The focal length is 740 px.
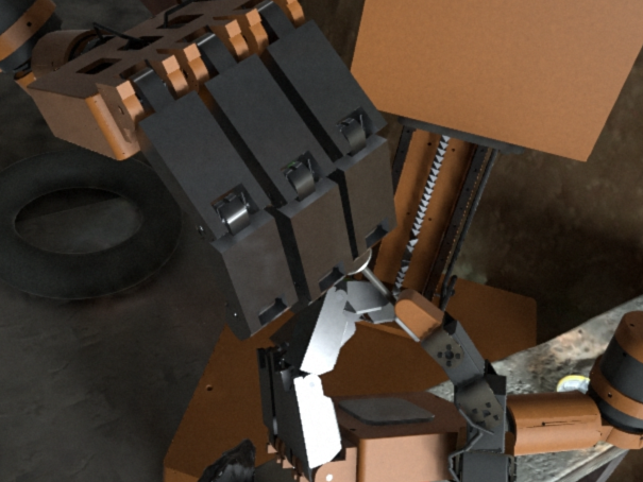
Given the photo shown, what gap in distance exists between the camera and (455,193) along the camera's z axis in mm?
1299

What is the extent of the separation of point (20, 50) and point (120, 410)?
44.98 inches

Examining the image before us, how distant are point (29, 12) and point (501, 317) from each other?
46.25 inches

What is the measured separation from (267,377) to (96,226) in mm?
1497

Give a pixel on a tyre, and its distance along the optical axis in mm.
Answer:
(24,271), 1690 mm

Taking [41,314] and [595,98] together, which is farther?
[41,314]

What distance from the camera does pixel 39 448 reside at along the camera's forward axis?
1471mm

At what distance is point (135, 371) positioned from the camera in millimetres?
1649

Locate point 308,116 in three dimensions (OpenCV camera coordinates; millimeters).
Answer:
(-6, -61, 363)

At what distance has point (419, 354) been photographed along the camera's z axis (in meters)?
1.41

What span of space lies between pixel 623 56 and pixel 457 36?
17.4cm

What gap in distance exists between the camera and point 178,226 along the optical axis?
6.242 ft

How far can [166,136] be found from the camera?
0.33 metres

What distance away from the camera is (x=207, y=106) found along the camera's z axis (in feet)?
1.16

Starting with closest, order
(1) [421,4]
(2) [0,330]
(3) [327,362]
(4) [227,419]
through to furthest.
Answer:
(3) [327,362]
(1) [421,4]
(4) [227,419]
(2) [0,330]

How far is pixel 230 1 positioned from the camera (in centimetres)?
42.3

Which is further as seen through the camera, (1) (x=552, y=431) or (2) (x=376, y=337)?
(2) (x=376, y=337)

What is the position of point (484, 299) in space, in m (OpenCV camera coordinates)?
(0.331, 0.120, 1.552)
